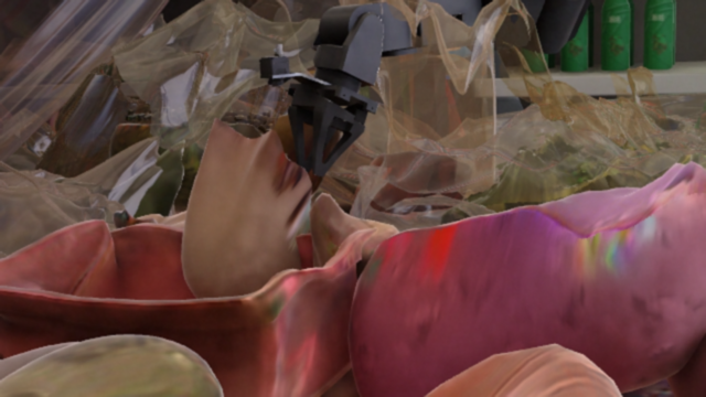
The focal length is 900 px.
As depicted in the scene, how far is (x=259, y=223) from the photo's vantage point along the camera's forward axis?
729mm

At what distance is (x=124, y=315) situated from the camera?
0.597 m

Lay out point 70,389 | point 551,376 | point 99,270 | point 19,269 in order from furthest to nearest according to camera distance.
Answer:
point 99,270, point 19,269, point 70,389, point 551,376

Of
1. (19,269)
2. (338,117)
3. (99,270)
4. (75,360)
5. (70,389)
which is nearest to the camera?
(70,389)

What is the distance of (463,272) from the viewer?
0.638m

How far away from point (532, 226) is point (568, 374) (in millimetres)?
200

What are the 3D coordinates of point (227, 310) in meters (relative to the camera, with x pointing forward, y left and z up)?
(0.567, 0.079, -0.071)

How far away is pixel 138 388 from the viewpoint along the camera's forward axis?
479 millimetres

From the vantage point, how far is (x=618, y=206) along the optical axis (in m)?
0.604

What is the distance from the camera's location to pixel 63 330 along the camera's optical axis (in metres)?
0.638

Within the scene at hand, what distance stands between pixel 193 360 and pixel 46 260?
0.934 ft

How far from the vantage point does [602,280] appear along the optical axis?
0.549 m

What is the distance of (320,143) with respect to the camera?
103.9cm

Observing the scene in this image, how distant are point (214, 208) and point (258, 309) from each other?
20.5cm

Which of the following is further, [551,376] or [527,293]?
[527,293]

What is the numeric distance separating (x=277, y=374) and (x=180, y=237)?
0.235 metres

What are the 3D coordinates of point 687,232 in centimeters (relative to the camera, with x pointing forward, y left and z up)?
(54.6, -20.4, -2.1)

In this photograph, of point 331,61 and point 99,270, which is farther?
point 331,61

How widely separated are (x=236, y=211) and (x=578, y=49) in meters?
1.807

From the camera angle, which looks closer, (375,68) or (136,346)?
(136,346)

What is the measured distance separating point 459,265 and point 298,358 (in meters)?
0.133

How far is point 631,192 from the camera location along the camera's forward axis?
64.2 centimetres

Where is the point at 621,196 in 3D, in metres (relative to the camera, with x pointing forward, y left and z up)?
(0.628, -0.188, 0.001)
